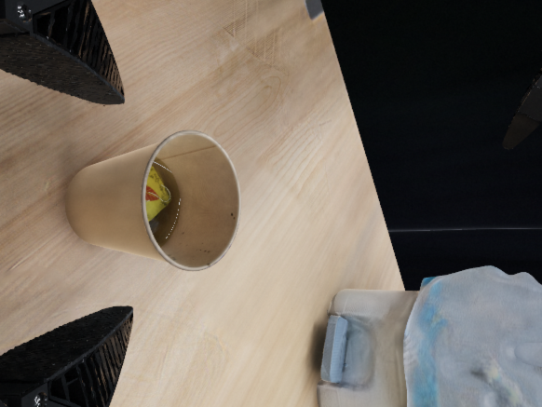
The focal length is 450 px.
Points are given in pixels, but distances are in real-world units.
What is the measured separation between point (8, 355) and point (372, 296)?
43.1 cm

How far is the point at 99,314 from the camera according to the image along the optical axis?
179mm

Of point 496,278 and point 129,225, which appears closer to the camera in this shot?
point 129,225

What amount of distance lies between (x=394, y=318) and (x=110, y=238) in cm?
33.4

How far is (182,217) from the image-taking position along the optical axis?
28.9 cm

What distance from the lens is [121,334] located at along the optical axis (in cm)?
16.8

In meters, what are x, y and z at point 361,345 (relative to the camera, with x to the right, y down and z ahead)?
(0.099, 0.155, 0.495)

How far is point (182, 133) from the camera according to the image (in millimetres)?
234

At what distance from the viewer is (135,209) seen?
219 millimetres

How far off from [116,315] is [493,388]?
0.36m

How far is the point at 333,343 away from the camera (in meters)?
0.47

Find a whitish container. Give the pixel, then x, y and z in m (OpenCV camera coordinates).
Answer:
[447,340], at (0.167, 0.130, 0.428)

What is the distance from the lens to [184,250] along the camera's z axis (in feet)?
0.88

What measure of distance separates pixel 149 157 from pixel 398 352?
35.2cm

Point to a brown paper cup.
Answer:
(208, 229)

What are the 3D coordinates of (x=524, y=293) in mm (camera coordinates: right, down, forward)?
(245, 87, 435)

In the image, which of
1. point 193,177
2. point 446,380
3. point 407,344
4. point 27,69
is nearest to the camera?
point 27,69

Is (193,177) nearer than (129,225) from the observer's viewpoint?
No

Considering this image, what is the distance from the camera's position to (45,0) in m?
0.13
